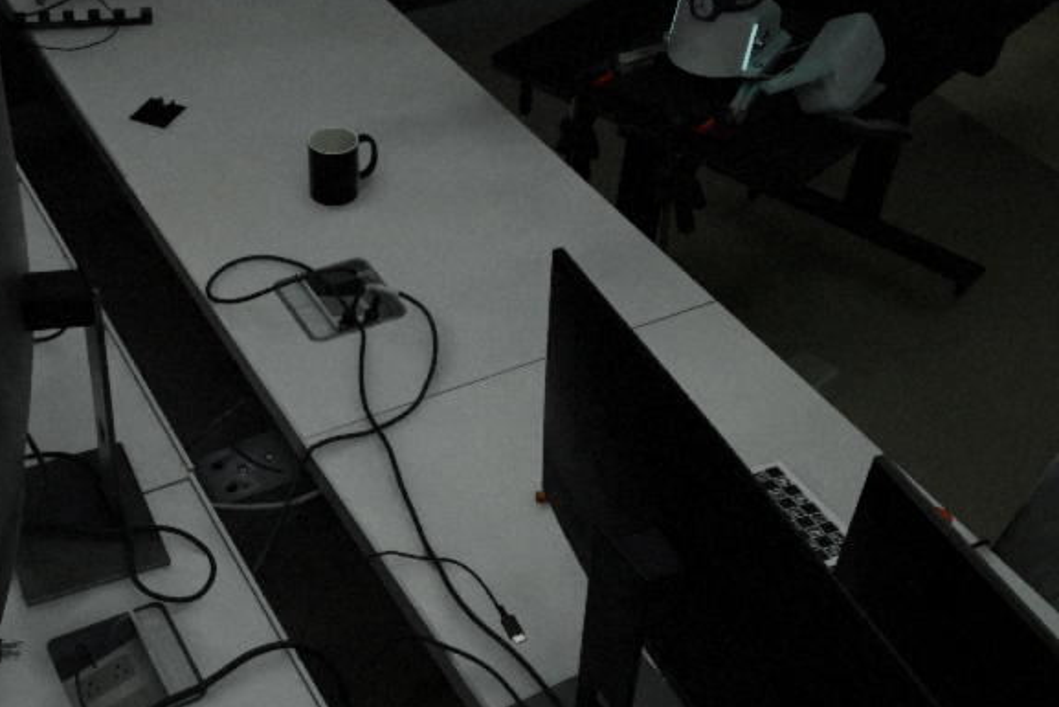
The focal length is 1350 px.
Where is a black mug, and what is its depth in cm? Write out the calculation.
Position in the image: (329, 171)
Opposite edges: (343, 128), (343, 205)
Apparent span = 205 - 128 = 77 px
True span ≈ 12.1 cm
Distance from the camera = focal length × true span / apparent span = 1350 × 12.1 / 77 = 212.1 cm
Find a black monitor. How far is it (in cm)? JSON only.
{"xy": [736, 630], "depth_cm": 112.2}
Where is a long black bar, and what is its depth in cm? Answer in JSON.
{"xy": [122, 19], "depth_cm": 259.8}
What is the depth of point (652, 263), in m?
2.072
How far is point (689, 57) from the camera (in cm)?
220.9
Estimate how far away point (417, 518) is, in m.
1.692
